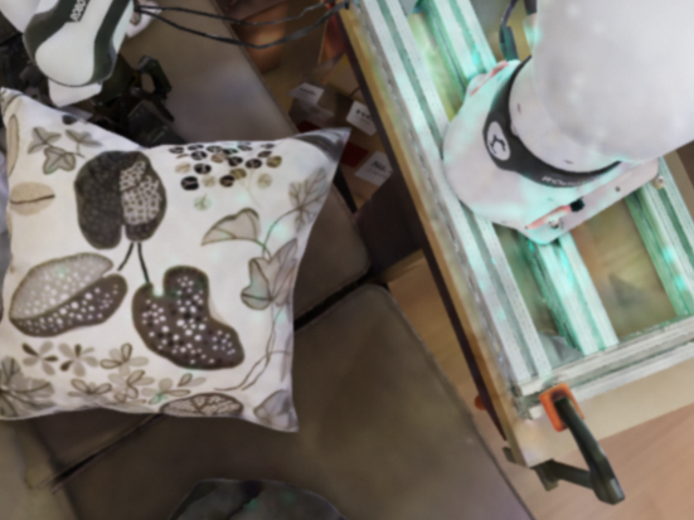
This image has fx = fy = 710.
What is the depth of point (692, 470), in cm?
150.8
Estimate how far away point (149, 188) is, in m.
0.833
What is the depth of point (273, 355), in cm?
91.8
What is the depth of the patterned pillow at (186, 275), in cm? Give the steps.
Actual span ~ 35.2 cm
Edges: (11, 255), (293, 288)
Span in the image = sqrt((293 - 11)**2 + (288 - 255)**2) = 284 px
Distance from the camera = focal length * actual span / span in the image = 710 * 35.2 / 284 = 88.0 cm
